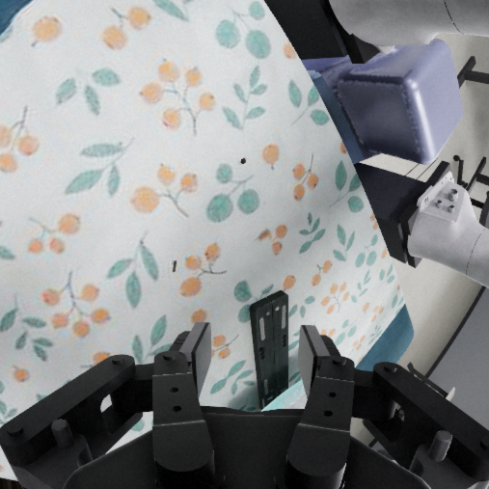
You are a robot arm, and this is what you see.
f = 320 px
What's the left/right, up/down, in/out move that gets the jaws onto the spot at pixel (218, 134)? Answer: In the end effector's own frame, reaching the spot at pixel (218, 134) takes a move of 0.040 m left, 0.144 m up and 0.190 m forward.
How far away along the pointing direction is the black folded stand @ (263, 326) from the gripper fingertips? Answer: The along-axis distance from the fingertips to the black folded stand @ (263, 326) works out to 0.295 m.
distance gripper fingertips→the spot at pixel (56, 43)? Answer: Right now, the spot at pixel (56, 43) is 0.281 m from the gripper tips.
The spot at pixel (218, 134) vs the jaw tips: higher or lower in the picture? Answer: In the picture, the spot at pixel (218, 134) appears higher than the jaw tips.
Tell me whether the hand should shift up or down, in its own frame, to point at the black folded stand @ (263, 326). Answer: For pointing at the black folded stand @ (263, 326), the required vertical shift in the gripper's frame is down.
